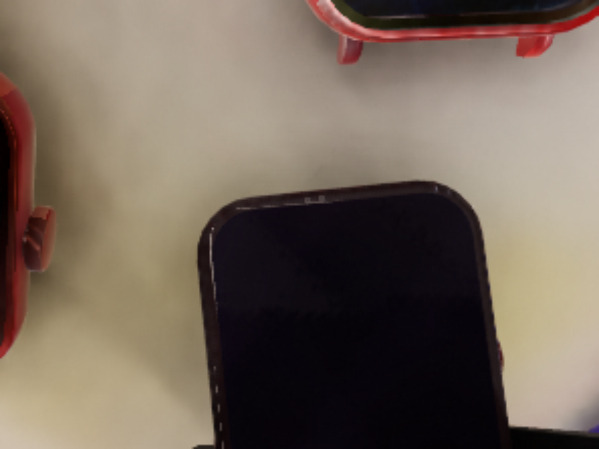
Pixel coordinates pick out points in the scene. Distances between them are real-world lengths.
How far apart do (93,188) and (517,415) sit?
3.35 inches

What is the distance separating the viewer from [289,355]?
0.063m

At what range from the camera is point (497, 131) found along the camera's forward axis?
0.276ft

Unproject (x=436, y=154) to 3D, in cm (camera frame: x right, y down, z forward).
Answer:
(1.8, -1.0, 8.4)

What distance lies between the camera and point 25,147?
6.3 cm

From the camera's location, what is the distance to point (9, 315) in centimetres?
7.0

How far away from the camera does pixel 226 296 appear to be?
6.2 centimetres

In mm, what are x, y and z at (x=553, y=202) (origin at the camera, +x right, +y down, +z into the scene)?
(36, -3, 91)

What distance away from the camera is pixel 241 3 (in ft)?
0.231

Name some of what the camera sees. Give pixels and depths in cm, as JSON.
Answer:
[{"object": "smartwatch component", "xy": [319, 337], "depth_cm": 6.3}]

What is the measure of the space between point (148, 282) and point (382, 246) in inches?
1.53

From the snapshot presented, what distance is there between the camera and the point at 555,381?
10.7 cm

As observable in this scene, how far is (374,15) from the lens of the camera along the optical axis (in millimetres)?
66
